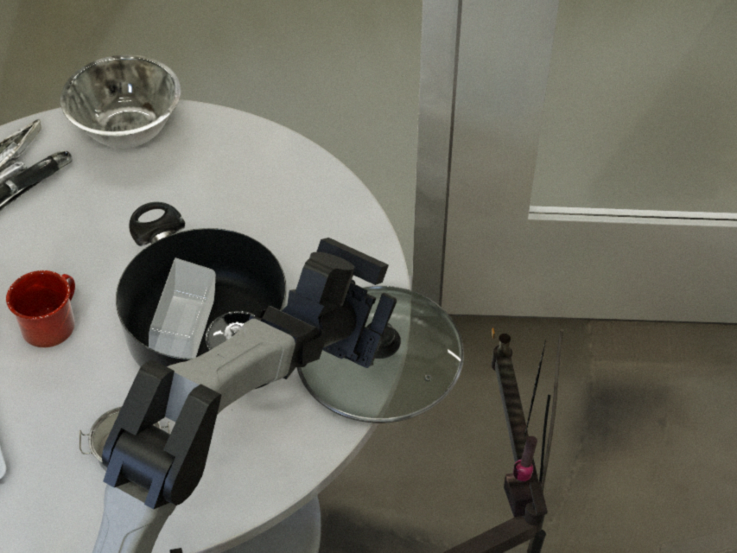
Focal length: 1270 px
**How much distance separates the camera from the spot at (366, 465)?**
2.60 meters

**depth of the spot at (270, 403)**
1.83 meters

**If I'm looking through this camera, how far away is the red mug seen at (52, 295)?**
1.91 meters

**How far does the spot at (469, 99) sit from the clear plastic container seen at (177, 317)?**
0.79 meters

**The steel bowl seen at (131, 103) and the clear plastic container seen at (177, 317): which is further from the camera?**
the steel bowl

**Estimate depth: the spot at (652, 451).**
2.62 meters

